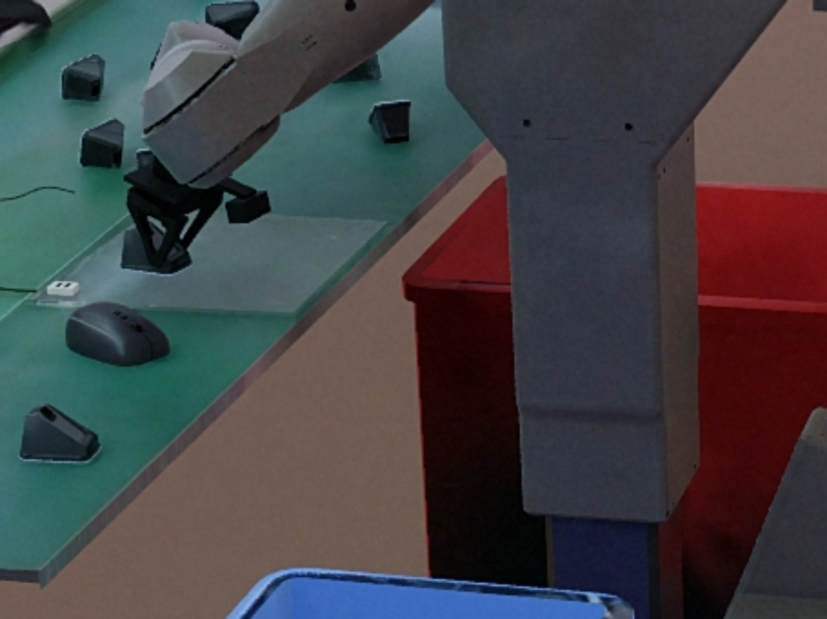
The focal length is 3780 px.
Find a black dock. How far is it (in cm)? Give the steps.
Position in the image: (48, 431)
Opposite edges: (23, 431), (97, 436)
Size in pixels = sqrt((97 - 23)^2 + (436 - 431)^2) = 74 px
Real size: about 6.9 cm
Distance from the camera = focal length * real size / size in pixels = 3780 * 6.9 / 74 = 352.5 cm
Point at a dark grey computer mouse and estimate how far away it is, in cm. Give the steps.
Position in the image: (128, 338)
Opposite edges: (67, 320), (170, 351)
Size in pixels = sqrt((170 - 67)^2 + (351 - 320)^2) = 108 px
Real size: about 11.3 cm
Distance from the camera = focal length * real size / size in pixels = 3780 * 11.3 / 108 = 395.5 cm
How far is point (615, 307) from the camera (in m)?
3.829
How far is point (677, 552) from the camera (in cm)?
405.5
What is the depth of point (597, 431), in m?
3.899
